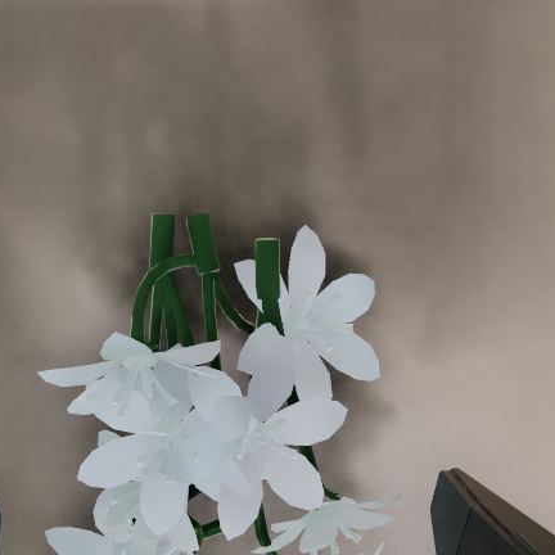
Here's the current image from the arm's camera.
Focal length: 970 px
Is the gripper lined up with point (308, 246) to within 1 cm? (Y/N) Answer: N
Estimate the camera's range to point (330, 183). Give it in centimetres. Answer: 15.8 cm
How far does the hand need to go straight ahead to be even with point (278, 14)? Give it in centimetres. Answer: 5.3 cm
Is the gripper lined up with point (278, 14) to within 2 cm? (Y/N) Answer: N
